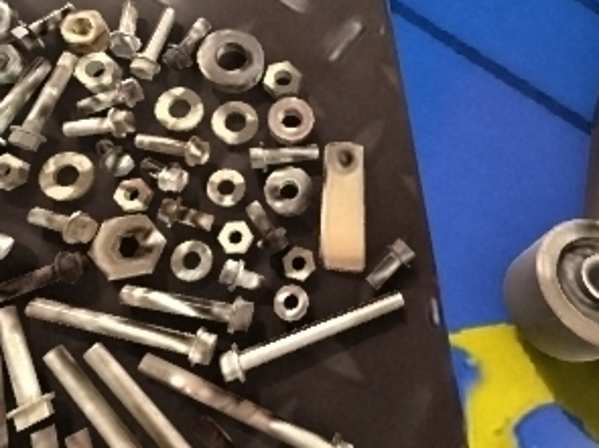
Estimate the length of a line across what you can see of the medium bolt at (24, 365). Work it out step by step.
Physical size ≈ 3.0 cm
Edge pixels: (19, 318), (32, 423)
Apparent size = √((32 - 19)² + (423 - 318)²) = 106 px
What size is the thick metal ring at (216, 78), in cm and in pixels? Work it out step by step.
Physical size ≈ 2.4 cm
Edge pixels: (197, 60), (263, 60)
Apparent size = 263 - 197 = 66 px
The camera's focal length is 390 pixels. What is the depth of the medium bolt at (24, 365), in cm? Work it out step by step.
Distance from the camera = focal length · physical size / apparent size = 390 · 3.0 / 106 = 11.0 cm
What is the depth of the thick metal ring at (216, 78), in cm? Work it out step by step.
Distance from the camera = focal length · physical size / apparent size = 390 · 2.4 / 66 = 14.2 cm
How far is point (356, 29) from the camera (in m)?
0.16
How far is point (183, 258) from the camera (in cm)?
13.3
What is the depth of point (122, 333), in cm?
11.8
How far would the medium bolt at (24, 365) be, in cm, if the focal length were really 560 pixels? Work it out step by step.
Distance from the camera = focal length · physical size / apparent size = 560 · 3.0 / 106 = 15.8 cm
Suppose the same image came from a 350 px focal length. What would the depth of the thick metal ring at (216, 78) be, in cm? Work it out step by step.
Distance from the camera = focal length · physical size / apparent size = 350 · 2.4 / 66 = 12.7 cm
